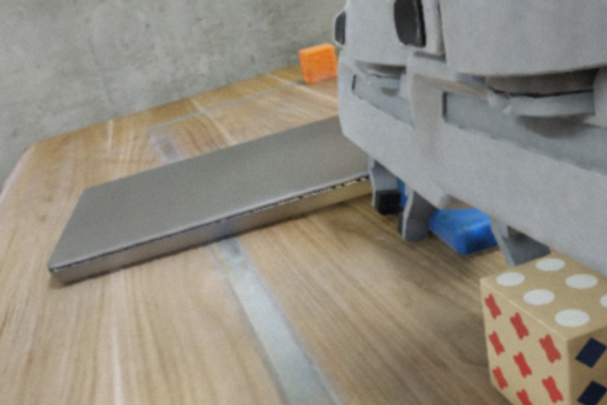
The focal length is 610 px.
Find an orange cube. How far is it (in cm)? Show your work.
Pixel: (315, 65)
Opposite edges: (315, 45), (323, 81)
Apparent span = sqrt((323 - 315)**2 + (81 - 45)**2) = 37 px
True span ~ 6.3 cm
Distance from the camera = focal length * true span / apparent span = 610 * 6.3 / 37 = 103.9 cm
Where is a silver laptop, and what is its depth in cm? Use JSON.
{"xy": [293, 176], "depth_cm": 55.6}
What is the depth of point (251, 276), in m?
0.448
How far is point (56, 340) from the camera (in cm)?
43.2
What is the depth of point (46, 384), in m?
0.381
